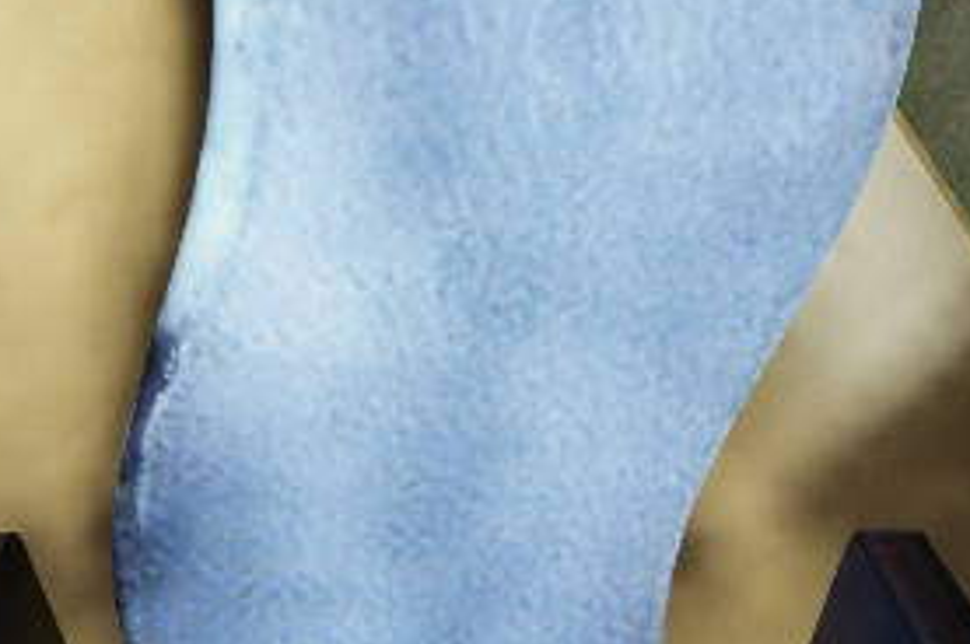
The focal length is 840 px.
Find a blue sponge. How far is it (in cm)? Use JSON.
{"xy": [456, 281], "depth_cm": 8.0}
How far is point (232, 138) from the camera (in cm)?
7.6
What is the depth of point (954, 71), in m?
0.785
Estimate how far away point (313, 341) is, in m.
0.082
